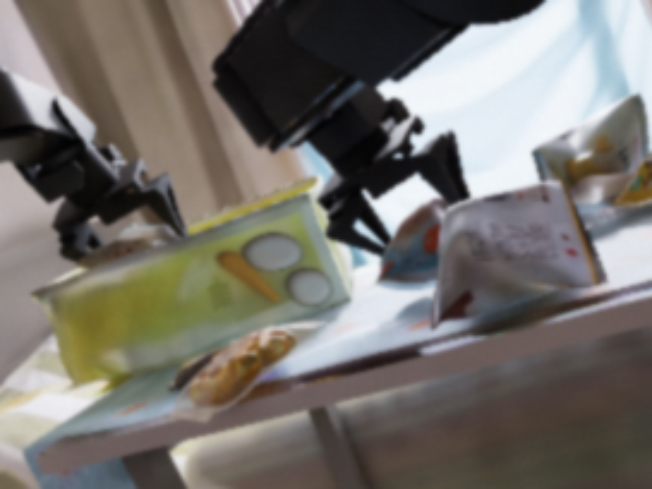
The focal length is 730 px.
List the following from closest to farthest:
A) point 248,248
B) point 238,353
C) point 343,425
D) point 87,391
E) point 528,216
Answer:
1. point 528,216
2. point 238,353
3. point 248,248
4. point 343,425
5. point 87,391

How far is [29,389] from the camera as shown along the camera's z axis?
174.2cm

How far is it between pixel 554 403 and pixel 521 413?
1.84 inches

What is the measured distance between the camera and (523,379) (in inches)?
35.30

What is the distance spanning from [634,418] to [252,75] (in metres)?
0.63

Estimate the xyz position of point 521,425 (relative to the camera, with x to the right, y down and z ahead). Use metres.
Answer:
(0.256, 0.237, 0.911)

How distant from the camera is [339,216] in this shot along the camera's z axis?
26.72 inches

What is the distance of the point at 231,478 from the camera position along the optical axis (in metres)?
1.08

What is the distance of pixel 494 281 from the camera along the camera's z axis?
48.3 centimetres

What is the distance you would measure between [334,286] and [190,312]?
153 mm

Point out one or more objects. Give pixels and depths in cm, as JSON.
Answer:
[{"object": "pale snack bag", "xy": [564, 164], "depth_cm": 69.1}, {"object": "waffle", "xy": [219, 394], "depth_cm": 55.0}]

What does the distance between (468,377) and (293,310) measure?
0.897 feet

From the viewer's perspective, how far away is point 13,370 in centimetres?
184.4

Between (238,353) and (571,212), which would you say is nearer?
(571,212)

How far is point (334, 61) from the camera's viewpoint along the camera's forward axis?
0.45 m

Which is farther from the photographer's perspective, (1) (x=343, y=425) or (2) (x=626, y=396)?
(1) (x=343, y=425)

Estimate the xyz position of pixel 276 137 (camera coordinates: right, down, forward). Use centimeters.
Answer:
(-3.3, -7.8, 56.5)

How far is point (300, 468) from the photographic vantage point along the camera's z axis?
3.417 feet
